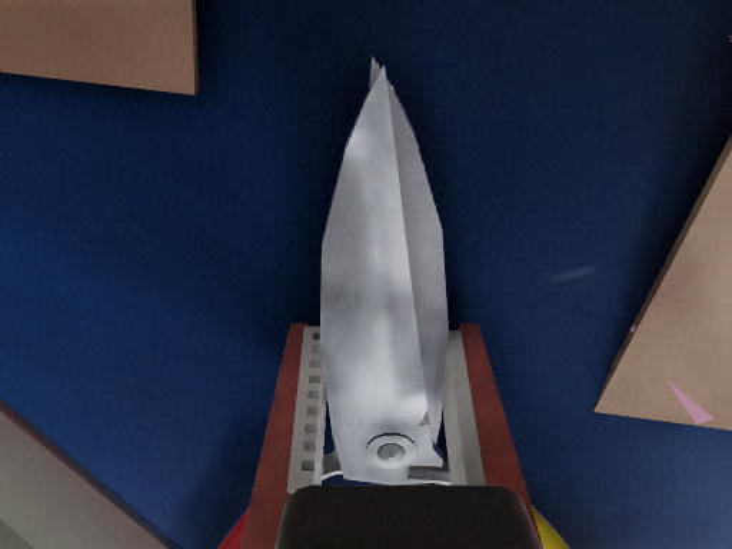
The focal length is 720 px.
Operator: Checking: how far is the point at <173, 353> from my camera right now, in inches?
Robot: 6.3 inches
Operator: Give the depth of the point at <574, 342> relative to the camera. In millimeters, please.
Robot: 158 millimeters
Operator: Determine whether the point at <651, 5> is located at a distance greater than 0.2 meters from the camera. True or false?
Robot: False
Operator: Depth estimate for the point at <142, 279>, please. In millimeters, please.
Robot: 149 millimeters
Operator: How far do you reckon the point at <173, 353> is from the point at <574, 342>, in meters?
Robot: 0.089 meters
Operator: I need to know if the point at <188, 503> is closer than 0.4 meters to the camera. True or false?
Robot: True
